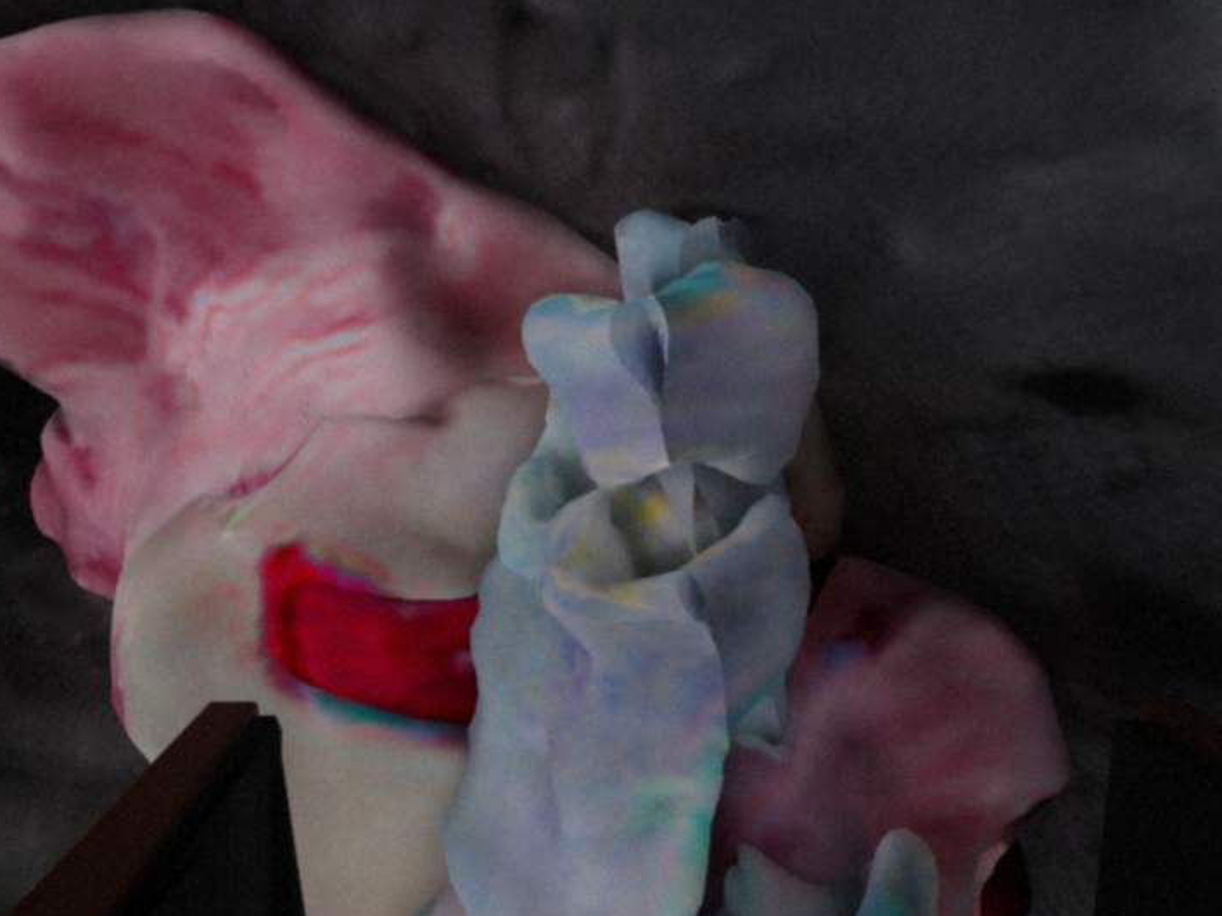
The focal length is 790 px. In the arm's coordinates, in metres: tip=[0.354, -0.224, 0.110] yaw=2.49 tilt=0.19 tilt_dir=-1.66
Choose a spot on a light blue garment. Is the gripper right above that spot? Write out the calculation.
Light blue garment: pixel (595, 607)
Spot straight below the gripper: (684, 751)
Error right in the picture ~ -0.010 m
Error up in the picture ~ 0.016 m
Picture right, in the arm's axes = (cos(yaw), sin(yaw)) = (cos(2.49), sin(2.49)) = (-0.795, 0.606)
Picture up, in the arm's axes = (-sin(yaw), cos(yaw)) = (-0.606, -0.795)
Move = error right * picture right + error up * picture up = -0.010 * (-0.795, 0.606) + 0.016 * (-0.606, -0.795) = (-0.002, -0.019) m
Goal = tip + move = (0.354, -0.224) + (-0.002, -0.019) = (0.352, -0.243) m
Length of the move = sqrt((-0.002)**2 + (-0.019)**2) = 0.019 m
Lined up (within 0.02 m)? 0.019 < 0.02, so yes
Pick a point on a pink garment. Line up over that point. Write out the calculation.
Pink garment: pixel (311, 268)
Spot straight below the gripper: (684, 751)
Error right in the picture ~ -0.061 m
Error up in the picture ~ 0.062 m
Picture right, in the arm's axes = (cos(yaw), sin(yaw)) = (cos(2.49), sin(2.49)) = (-0.795, 0.606)
Picture up, in the arm's axes = (-sin(yaw), cos(yaw)) = (-0.606, -0.795)
Move = error right * picture right + error up * picture up = -0.061 * (-0.795, 0.606) + 0.062 * (-0.606, -0.795) = (0.011, -0.086) m
Goal = tip + move = (0.354, -0.224) + (0.011, -0.086) = (0.365, -0.310) m
Length of the move = sqrt(0.011**2 + (-0.086)**2) = 0.087 m
Lined up to begin with (within 0.02 m)? 0.087 >= 0.02, so no
